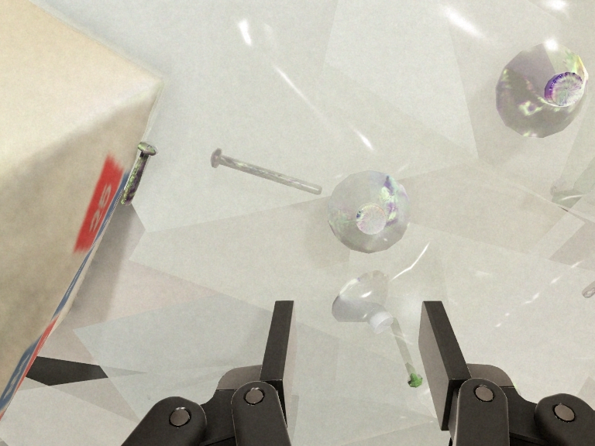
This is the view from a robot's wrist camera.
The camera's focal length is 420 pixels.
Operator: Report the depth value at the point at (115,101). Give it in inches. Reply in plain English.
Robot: I'd estimate 4.5 inches.
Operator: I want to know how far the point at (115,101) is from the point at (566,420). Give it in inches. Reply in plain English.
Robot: About 5.4 inches apart.
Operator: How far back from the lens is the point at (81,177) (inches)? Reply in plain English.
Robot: Around 4.2 inches.
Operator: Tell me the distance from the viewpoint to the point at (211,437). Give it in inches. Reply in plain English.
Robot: 4.2 inches from the camera.
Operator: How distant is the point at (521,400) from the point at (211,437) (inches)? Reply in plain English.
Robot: Straight line: 3.2 inches.
